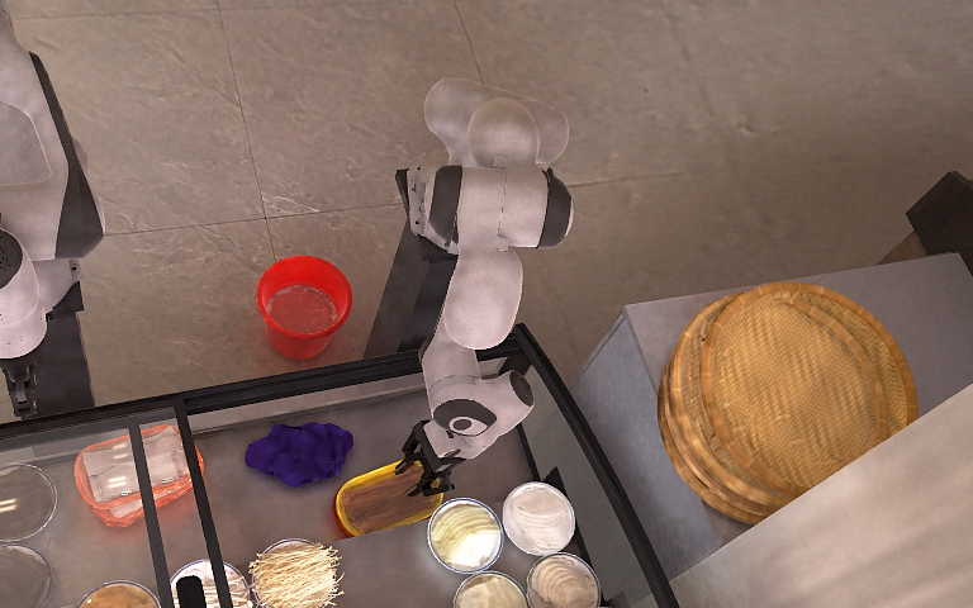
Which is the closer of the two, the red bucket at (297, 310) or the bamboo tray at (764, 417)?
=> the bamboo tray
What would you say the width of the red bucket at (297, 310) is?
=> 0.24m
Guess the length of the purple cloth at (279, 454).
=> 0.19m
